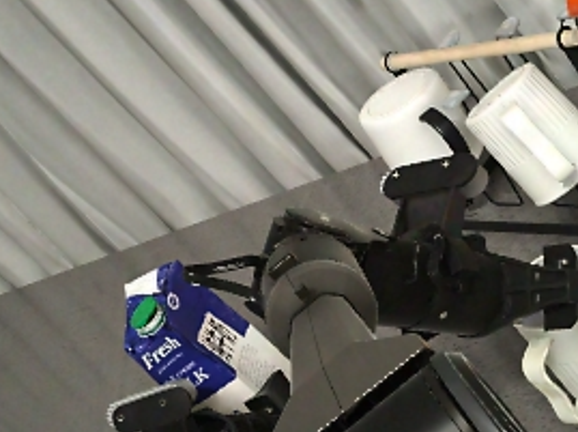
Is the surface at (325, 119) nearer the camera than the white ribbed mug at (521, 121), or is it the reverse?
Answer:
The white ribbed mug at (521, 121)
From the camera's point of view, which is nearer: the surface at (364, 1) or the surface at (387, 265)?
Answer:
The surface at (387, 265)
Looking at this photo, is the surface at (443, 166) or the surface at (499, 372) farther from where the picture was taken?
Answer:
The surface at (499, 372)
